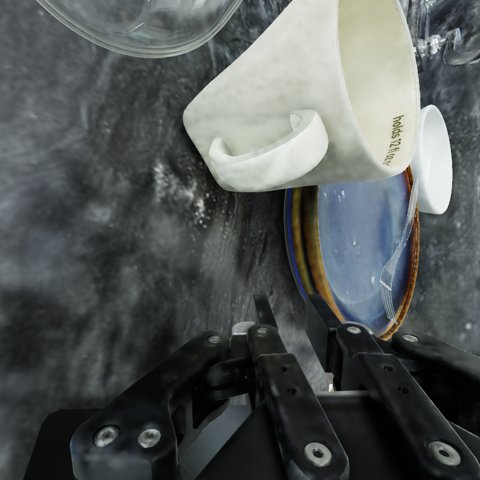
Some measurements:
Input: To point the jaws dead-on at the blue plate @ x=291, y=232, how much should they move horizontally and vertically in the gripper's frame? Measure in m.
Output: right 0.017; up 0.028
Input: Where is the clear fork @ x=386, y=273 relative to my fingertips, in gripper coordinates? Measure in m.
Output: right 0.137; down 0.032; forward 0.157
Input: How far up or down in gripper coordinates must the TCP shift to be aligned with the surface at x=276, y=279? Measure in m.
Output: down 0.013
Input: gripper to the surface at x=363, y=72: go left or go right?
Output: right
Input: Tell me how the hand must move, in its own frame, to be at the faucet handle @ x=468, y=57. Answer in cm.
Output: right 27.6; up 21.6; forward 27.6
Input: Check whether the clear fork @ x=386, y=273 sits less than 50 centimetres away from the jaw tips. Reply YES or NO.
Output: YES
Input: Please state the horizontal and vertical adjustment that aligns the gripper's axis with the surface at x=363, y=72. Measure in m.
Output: right 0.050; up 0.130
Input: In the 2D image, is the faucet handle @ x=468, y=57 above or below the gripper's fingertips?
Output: above
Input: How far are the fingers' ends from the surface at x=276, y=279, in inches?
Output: 3.6
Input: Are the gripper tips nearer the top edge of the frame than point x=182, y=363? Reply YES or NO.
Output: YES
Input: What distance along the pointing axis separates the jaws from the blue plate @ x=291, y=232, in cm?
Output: 7.7
